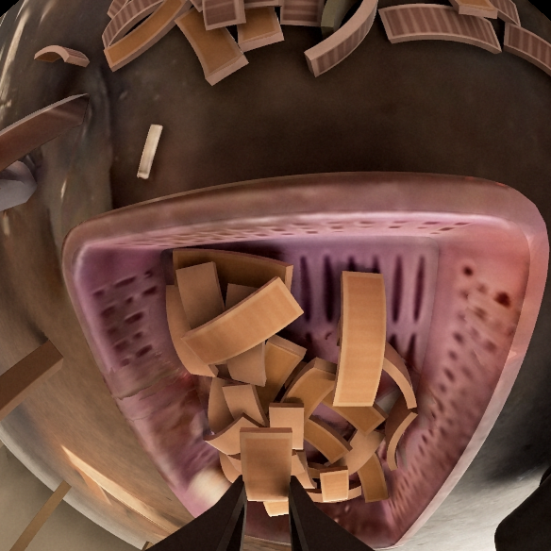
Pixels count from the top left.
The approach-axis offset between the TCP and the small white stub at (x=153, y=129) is three centimetres.
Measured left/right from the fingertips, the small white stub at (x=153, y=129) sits six centimetres left.
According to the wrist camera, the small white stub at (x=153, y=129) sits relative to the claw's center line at eighteen centimetres up.
